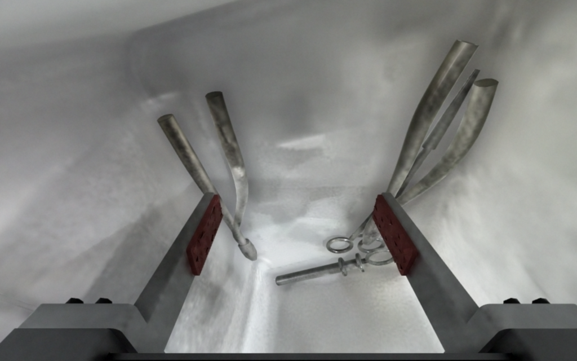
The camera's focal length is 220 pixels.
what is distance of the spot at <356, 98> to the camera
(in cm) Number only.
11.3
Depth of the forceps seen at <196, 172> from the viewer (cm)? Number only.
13.4
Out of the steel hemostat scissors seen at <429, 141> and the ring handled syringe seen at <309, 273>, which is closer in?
steel hemostat scissors
